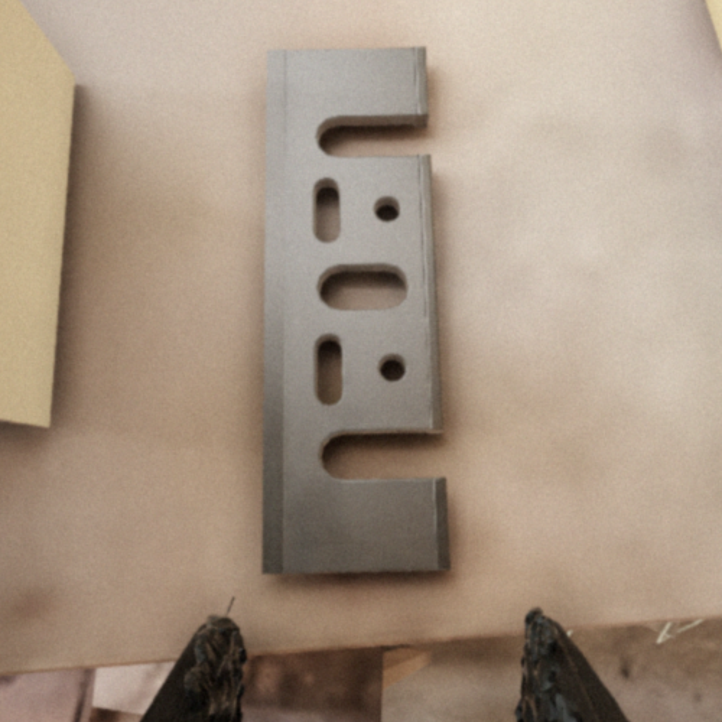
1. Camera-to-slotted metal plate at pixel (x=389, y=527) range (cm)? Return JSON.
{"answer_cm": 11.7}
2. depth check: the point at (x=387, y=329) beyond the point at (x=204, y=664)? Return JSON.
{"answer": true}
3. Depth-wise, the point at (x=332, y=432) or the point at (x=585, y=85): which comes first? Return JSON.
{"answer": "point at (x=332, y=432)"}
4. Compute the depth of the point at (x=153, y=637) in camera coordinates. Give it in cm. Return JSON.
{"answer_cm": 11.7}
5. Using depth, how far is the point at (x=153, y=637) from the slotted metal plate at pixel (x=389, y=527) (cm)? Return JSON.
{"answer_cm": 4.1}
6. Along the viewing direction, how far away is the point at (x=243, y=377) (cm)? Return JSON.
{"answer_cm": 12.7}
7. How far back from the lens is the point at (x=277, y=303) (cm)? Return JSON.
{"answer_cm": 12.5}
